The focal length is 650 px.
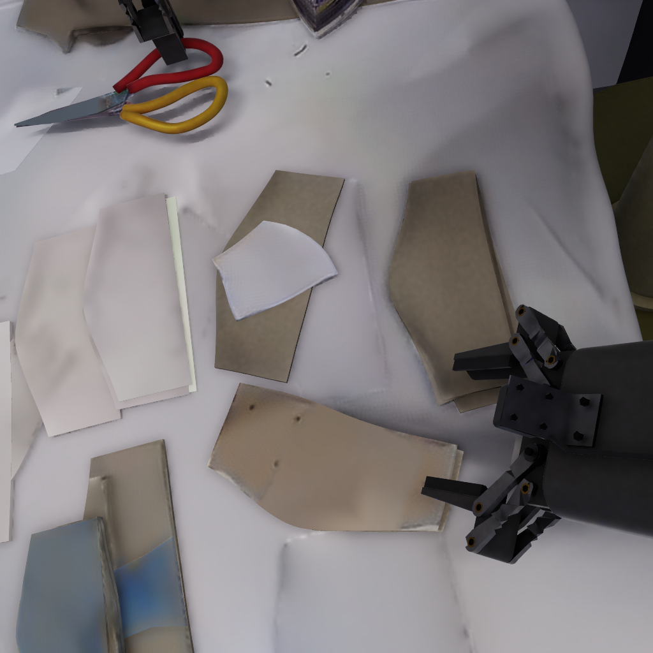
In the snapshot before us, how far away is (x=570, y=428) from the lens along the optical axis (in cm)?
33.1

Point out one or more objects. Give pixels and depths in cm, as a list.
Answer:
- flat tan panel (268, 433): 53.5 cm

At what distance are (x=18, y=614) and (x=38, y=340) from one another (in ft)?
0.761

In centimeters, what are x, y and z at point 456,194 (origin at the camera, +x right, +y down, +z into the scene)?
(11.5, -11.6, 57.3)

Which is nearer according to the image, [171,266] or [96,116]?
[171,266]

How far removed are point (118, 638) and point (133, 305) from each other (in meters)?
0.276

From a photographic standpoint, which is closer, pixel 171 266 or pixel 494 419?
pixel 494 419

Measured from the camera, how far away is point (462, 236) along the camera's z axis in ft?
1.833

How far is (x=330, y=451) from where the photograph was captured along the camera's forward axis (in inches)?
20.53

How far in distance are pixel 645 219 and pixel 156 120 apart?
589mm

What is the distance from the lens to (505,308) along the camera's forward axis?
0.538 m

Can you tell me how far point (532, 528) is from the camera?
0.374 meters

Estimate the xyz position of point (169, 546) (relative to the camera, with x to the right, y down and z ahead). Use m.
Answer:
(-0.126, 0.176, 0.518)

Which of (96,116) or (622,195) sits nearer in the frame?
(96,116)

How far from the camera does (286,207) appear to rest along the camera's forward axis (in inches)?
23.77

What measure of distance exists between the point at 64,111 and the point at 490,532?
56.6 centimetres

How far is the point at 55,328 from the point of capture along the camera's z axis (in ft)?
1.971

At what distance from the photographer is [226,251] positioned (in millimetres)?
598
